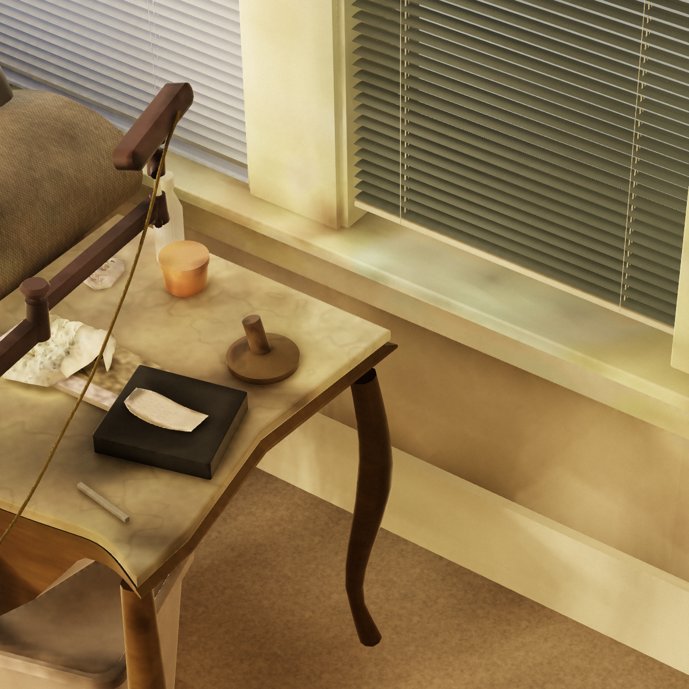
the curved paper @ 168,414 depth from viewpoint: 2.80 m.
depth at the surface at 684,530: 3.13 m.
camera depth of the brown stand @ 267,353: 2.91 m.
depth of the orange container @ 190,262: 3.02 m.
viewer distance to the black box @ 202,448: 2.75 m.
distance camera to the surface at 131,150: 2.44 m.
